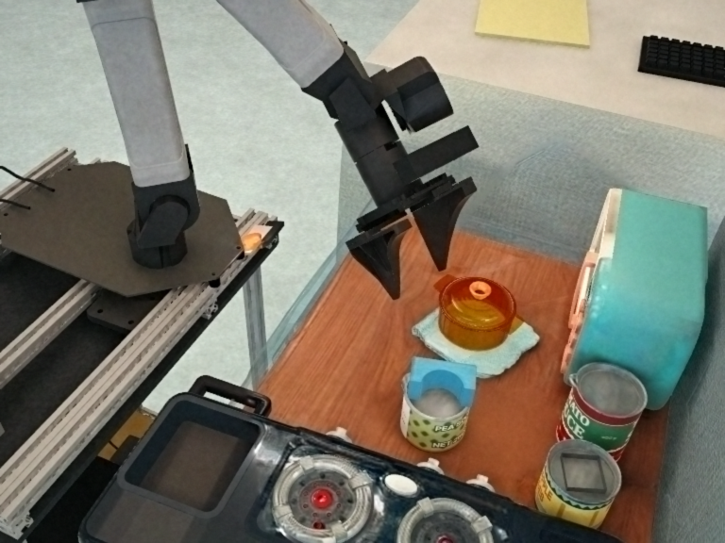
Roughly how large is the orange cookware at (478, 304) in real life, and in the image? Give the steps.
Physical size ≈ 8.8 cm
Endpoints: (439, 304), (516, 304)
Size in pixels = 516 - 439 = 77 px
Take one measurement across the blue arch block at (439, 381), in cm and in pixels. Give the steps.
Physical size ≈ 6.3 cm
Endpoints: (409, 377), (475, 386)
Size in pixels = sqrt((475 - 409)^2 + (386 - 377)^2) = 67 px
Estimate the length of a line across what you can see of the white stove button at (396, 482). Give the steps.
Physical size ≈ 3.0 cm
Endpoints: (385, 479), (417, 490)
Size in pixels = sqrt((417 - 385)^2 + (490 - 479)^2) = 34 px
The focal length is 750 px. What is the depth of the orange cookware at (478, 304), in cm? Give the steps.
Distance from the camera = focal length * physical size / size in pixels = 750 * 8.8 / 77 = 85.7 cm
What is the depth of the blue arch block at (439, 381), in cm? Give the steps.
Distance from the camera = focal length * physical size / size in pixels = 750 * 6.3 / 67 = 70.5 cm
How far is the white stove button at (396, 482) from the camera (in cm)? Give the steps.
Distance from the camera = focal length * physical size / size in pixels = 750 * 3.0 / 34 = 66.2 cm
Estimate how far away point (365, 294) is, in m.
0.911
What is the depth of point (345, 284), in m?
0.923
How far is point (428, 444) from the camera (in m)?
0.737
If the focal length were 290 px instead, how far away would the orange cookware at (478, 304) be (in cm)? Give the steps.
Distance from the camera = focal length * physical size / size in pixels = 290 * 8.8 / 77 = 33.1 cm
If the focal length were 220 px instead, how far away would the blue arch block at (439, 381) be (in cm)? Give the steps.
Distance from the camera = focal length * physical size / size in pixels = 220 * 6.3 / 67 = 20.7 cm
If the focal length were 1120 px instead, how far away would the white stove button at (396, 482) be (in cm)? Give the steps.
Distance from the camera = focal length * physical size / size in pixels = 1120 * 3.0 / 34 = 98.8 cm
